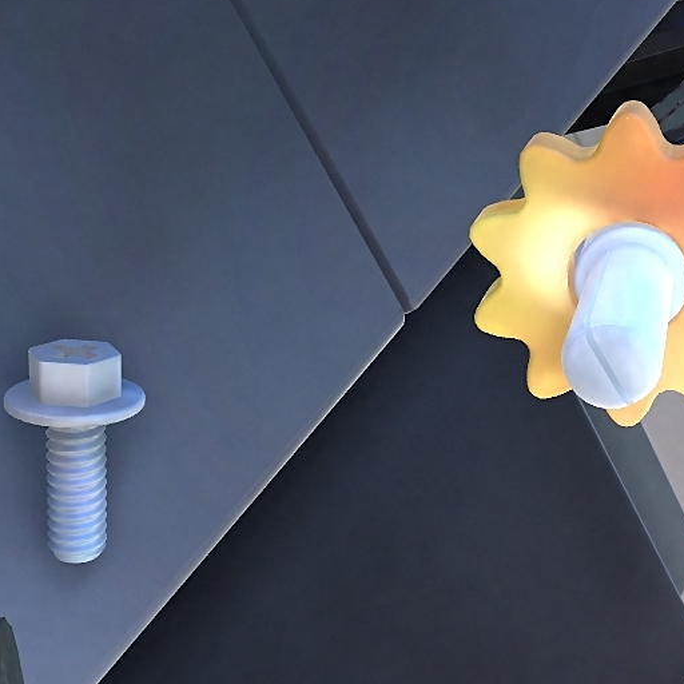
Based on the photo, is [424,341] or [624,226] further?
[424,341]

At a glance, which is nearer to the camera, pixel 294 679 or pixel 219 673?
pixel 219 673

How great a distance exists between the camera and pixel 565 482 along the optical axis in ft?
2.209

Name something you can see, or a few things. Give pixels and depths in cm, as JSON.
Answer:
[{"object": "grey plastic bolt", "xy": [80, 374], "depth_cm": 24.8}]

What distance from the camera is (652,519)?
2.642 feet

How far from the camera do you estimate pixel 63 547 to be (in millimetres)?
265

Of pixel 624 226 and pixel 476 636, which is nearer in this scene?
pixel 624 226

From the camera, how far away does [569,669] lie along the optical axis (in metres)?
0.680

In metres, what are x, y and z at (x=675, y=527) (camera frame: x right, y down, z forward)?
(0.267, 0.148, 0.829)

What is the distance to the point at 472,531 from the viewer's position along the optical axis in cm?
61.0

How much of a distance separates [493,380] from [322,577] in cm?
16.6

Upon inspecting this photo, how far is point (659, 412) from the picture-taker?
1.814m

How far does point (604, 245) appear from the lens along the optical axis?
6.76 inches

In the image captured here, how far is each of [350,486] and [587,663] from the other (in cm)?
26.1

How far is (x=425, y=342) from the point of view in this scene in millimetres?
580

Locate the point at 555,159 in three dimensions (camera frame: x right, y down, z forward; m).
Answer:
(0.034, -0.029, 0.169)

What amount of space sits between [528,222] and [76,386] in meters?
0.123
